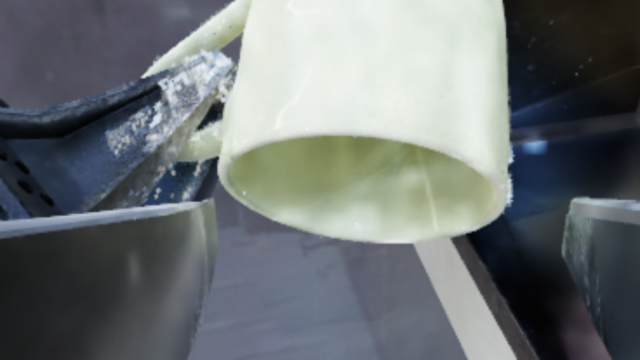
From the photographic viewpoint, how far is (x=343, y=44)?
16.3 cm

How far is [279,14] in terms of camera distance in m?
0.178

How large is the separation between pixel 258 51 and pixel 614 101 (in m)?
0.448

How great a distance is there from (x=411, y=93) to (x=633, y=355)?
9.1 centimetres

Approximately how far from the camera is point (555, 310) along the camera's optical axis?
371 millimetres

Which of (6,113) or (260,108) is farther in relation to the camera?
(6,113)

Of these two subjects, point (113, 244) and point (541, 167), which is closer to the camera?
point (113, 244)

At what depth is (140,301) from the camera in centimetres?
7.3

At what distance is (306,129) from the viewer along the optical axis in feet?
0.511

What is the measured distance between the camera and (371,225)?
9.06 inches

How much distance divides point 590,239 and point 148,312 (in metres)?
0.065

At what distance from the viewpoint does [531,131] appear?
1.750ft

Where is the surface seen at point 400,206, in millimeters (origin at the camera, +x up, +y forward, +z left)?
(-10, 230, -30)

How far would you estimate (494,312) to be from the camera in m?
0.397

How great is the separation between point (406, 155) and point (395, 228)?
0.030 metres

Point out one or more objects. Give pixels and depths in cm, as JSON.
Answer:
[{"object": "light green mug", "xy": [343, 70], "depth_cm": 16.0}]

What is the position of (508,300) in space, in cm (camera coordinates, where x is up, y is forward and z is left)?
(-7.4, 38.0, -11.7)

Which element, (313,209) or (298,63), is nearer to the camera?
(298,63)
